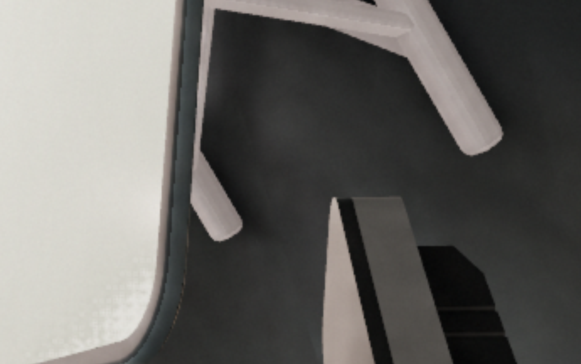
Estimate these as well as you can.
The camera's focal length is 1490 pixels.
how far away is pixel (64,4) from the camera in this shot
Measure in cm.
31.0 cm.
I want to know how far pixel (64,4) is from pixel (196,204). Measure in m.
0.225 m.
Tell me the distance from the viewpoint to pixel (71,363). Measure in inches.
10.7 in.
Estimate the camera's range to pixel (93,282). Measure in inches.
10.6 in.
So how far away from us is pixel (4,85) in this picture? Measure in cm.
33.4 cm.
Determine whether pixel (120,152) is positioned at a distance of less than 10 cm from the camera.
No.
